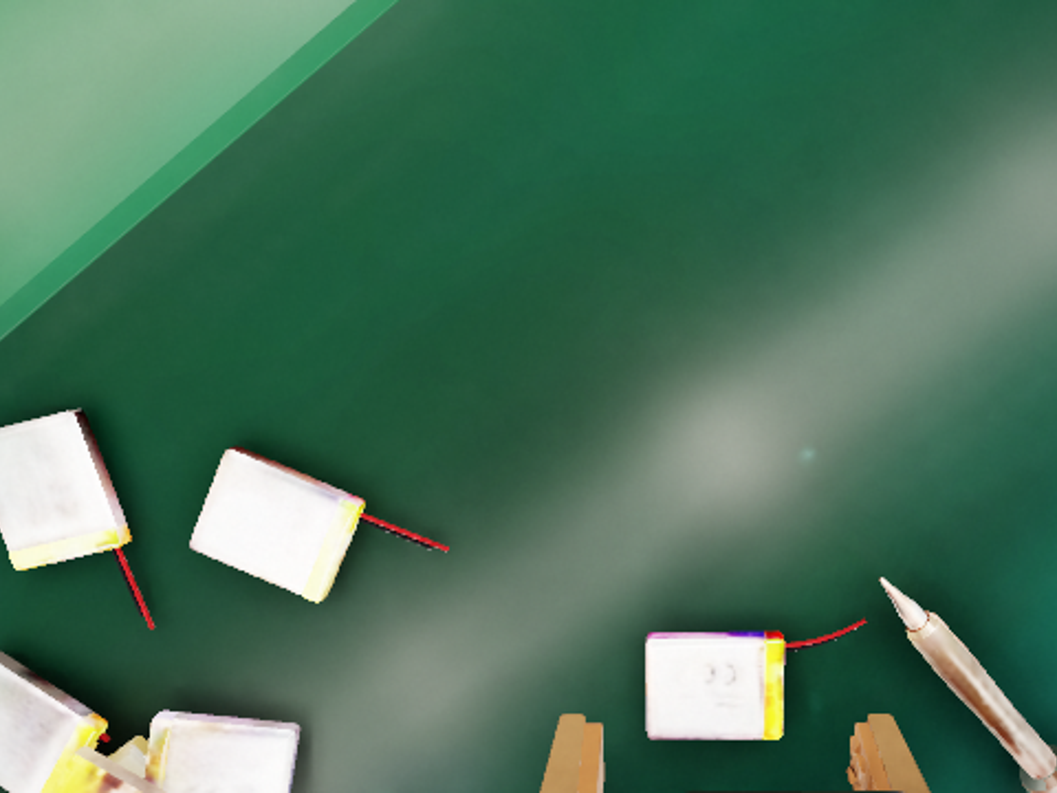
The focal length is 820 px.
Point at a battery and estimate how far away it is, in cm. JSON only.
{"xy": [51, 516], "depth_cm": 15.6}
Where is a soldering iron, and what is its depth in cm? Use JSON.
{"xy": [1000, 714], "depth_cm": 15.7}
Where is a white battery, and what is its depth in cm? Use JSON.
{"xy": [723, 697], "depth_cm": 16.3}
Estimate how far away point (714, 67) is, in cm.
14.6
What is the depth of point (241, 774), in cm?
16.3
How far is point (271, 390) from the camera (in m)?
0.156
